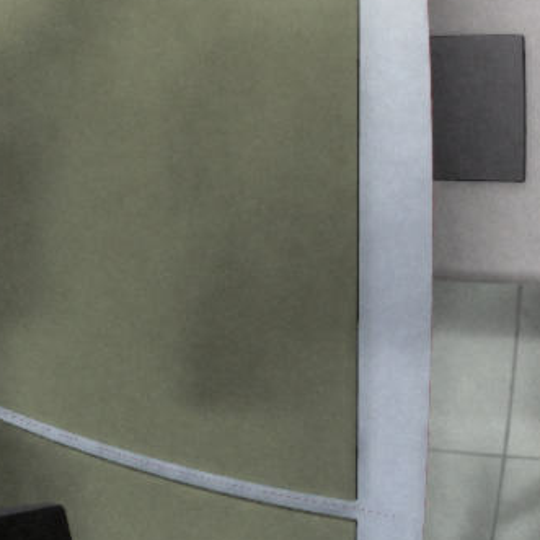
### Estimate depth: the spot at pixel x=253, y=444. [centimeters]
11.6 centimeters

### Tell me whether the spot at pixel x=380, y=103 is closer to the camera than the spot at pixel x=38, y=271.
Yep

### The spot at pixel x=475, y=57 to the spot at pixel x=364, y=377, how far, in centimeters?
64.5 centimeters

### Tell me how much more distant the spot at pixel x=475, y=57 is than the spot at pixel x=364, y=377. [centimeters]
51.6 centimeters

### Less than 8 centimeters from the camera: is that where the spot at pixel x=247, y=10 is?
Nope

